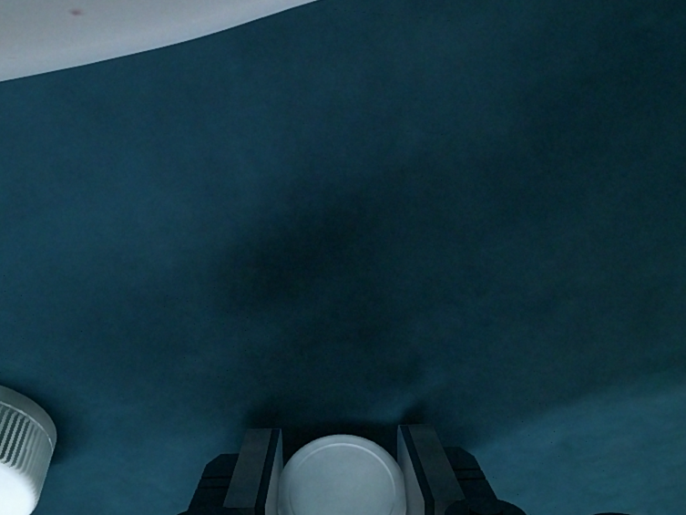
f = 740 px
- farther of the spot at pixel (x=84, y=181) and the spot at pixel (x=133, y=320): the spot at pixel (x=133, y=320)
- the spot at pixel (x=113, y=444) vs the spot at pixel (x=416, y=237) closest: the spot at pixel (x=416, y=237)
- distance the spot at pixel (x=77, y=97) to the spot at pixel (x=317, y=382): 70 mm
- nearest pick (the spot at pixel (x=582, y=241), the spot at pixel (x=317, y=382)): the spot at pixel (x=582, y=241)
